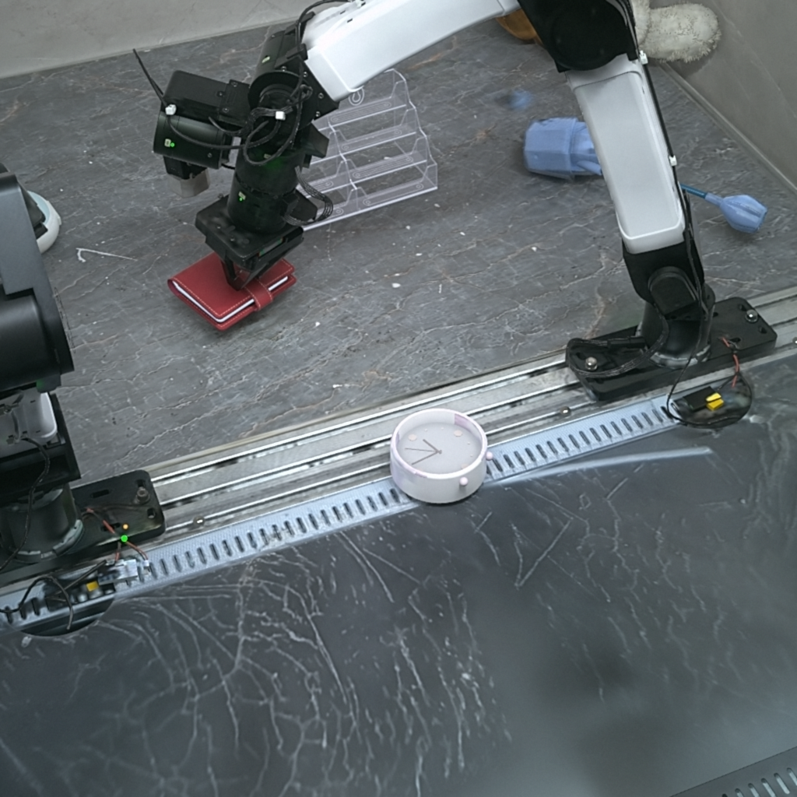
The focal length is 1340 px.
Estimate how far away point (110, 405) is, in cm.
125.7
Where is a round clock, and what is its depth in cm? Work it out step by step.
Position in the image: (454, 458)
Edge pixels: (390, 455), (493, 455)
Apparent size = 493 - 390 = 103 px
Actual size ≈ 8.9 cm
Distance from the camera = focal length · actual size / apparent size = 1340 · 8.9 / 103 = 115.8 cm
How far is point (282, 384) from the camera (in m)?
1.278
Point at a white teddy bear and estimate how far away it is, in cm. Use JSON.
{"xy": [678, 29], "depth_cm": 161.6}
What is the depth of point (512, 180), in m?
1.512
